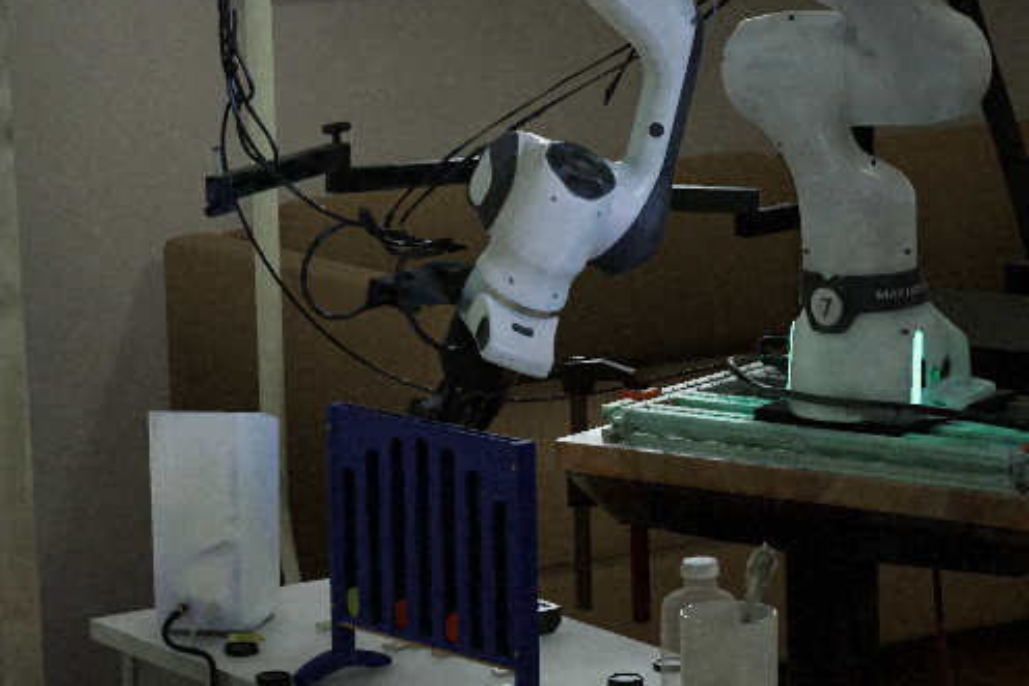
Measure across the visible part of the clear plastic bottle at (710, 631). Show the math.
True size ≈ 5.9 cm
Edge pixels: (662, 631), (738, 631)
Size in pixels = 738 - 662 = 76 px
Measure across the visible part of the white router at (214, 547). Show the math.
True size ≈ 21.0 cm
Edge pixels: (214, 412), (214, 635)
Size in pixels = 635 - 412 = 223 px
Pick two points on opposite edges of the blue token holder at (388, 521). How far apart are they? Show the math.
True size ≈ 20.2 cm
Edge pixels: (416, 646), (418, 418)
Size in pixels = sqrt((418 - 416)^2 + (646 - 418)^2) = 228 px
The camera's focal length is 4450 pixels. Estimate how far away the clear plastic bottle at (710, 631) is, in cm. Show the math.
Distance = focal length * true size / size in pixels = 4450 * 5.9 / 76 = 345.5 cm
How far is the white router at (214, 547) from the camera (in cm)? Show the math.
Distance = focal length * true size / size in pixels = 4450 * 21.0 / 223 = 419.1 cm
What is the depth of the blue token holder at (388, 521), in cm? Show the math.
Distance = focal length * true size / size in pixels = 4450 * 20.2 / 228 = 394.3 cm
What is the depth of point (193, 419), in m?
4.07
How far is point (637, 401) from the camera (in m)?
4.44
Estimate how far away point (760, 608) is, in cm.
375.9
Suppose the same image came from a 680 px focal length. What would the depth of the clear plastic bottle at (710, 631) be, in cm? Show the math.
Distance = focal length * true size / size in pixels = 680 * 5.9 / 76 = 52.8 cm
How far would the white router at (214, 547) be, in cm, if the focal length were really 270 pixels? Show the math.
Distance = focal length * true size / size in pixels = 270 * 21.0 / 223 = 25.4 cm
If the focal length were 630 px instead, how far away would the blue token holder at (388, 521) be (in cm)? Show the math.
Distance = focal length * true size / size in pixels = 630 * 20.2 / 228 = 55.8 cm
